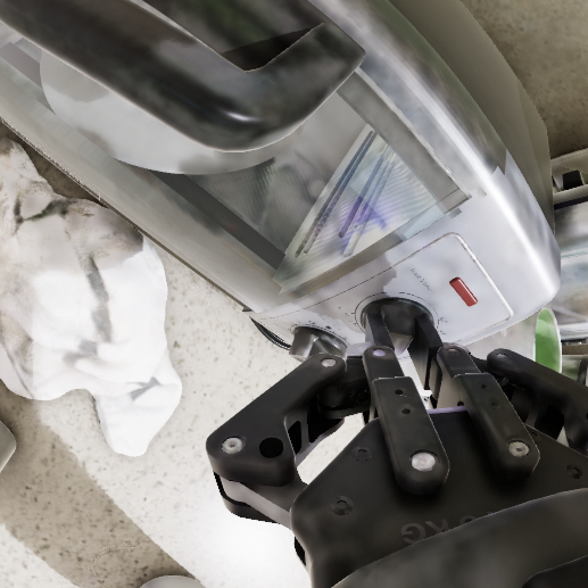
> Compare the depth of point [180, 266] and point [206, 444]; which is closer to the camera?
I'd say point [206, 444].
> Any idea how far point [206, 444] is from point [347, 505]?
Looks like 3.9cm.
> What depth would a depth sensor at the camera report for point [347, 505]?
Around 6.3cm.
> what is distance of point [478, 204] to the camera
I'd estimate 11.6cm.
